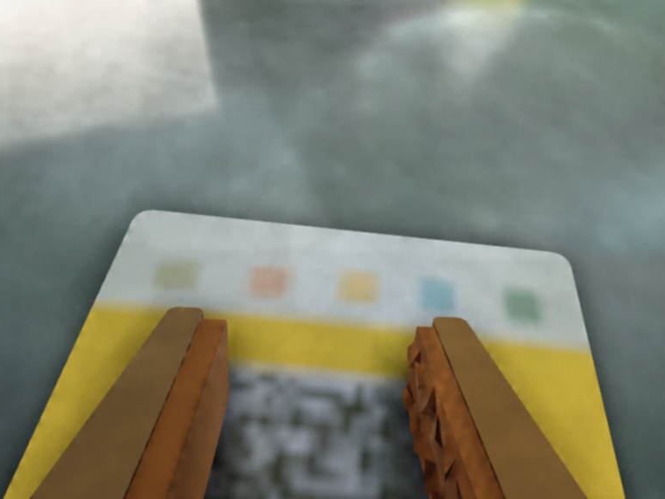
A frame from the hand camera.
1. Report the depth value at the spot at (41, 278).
The depth is 84 millimeters.
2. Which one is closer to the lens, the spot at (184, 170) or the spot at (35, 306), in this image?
the spot at (35, 306)
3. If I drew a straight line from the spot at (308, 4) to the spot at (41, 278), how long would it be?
They're about 107 millimeters apart.
